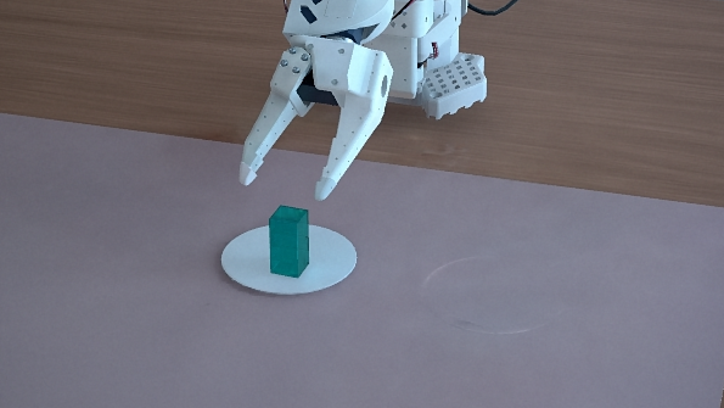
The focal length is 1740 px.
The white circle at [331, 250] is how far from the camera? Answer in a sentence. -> Measured from the camera, the white circle at [331, 250] is 115.4 centimeters away.
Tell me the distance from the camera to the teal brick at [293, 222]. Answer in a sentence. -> From where the picture was taken, the teal brick at [293, 222] is about 110.3 centimeters away.
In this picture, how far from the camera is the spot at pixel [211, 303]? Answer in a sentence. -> Measured from the camera, the spot at pixel [211, 303] is 110.2 centimeters away.
